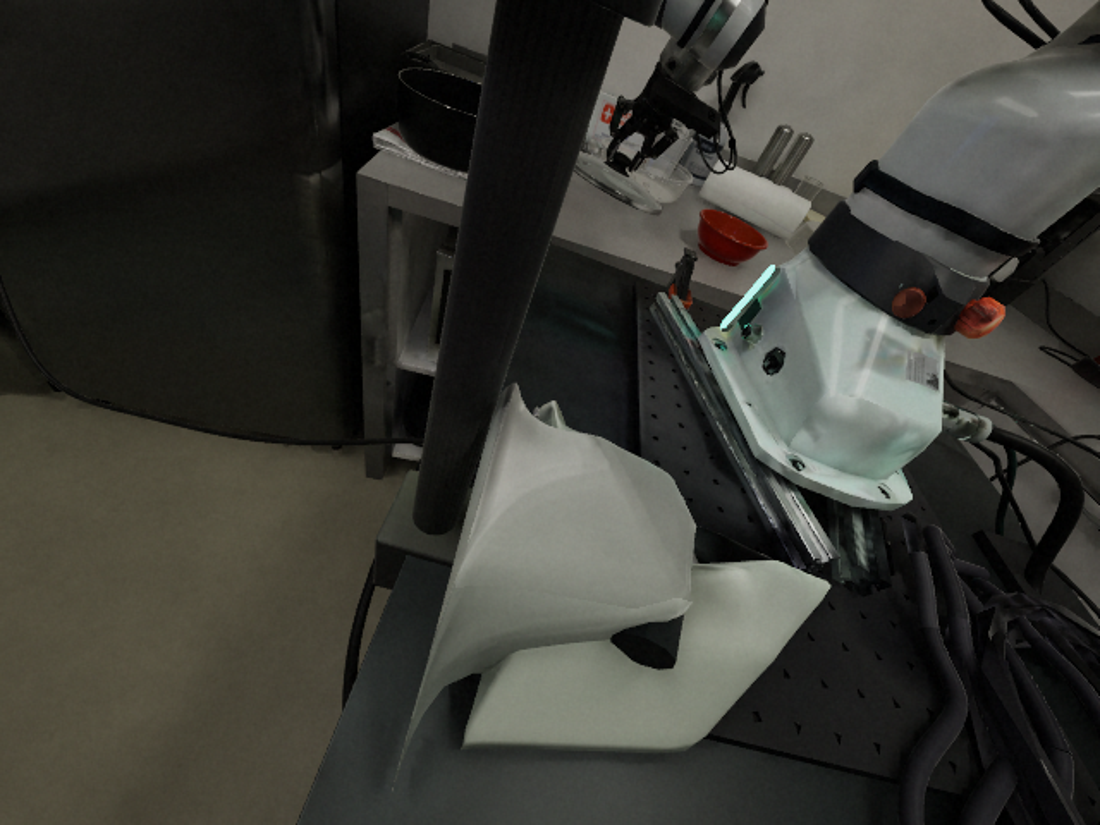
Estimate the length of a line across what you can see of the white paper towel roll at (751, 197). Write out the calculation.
Physical span ≈ 27.9 cm
Opposite edges: (708, 176), (800, 221)
Apparent span = √((800 − 708)² + (221 − 176)²) = 102 px
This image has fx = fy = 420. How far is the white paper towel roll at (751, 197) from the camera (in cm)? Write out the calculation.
Distance from the camera = focal length × physical span ÷ apparent span = 420 × 27.9 ÷ 102 = 114.9 cm
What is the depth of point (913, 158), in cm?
26.8
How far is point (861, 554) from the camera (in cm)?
28.7
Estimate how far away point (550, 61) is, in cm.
8.5
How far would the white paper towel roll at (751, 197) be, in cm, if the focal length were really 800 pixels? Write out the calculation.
Distance from the camera = focal length × physical span ÷ apparent span = 800 × 27.9 ÷ 102 = 218.8 cm
